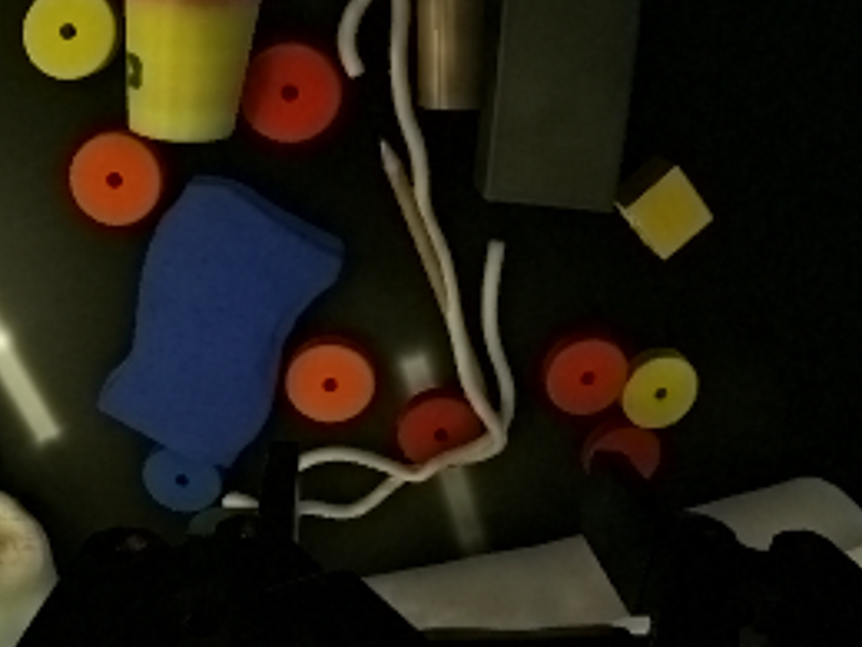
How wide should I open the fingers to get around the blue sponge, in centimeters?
6.2 centimetres
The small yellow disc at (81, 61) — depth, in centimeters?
24.2 centimetres
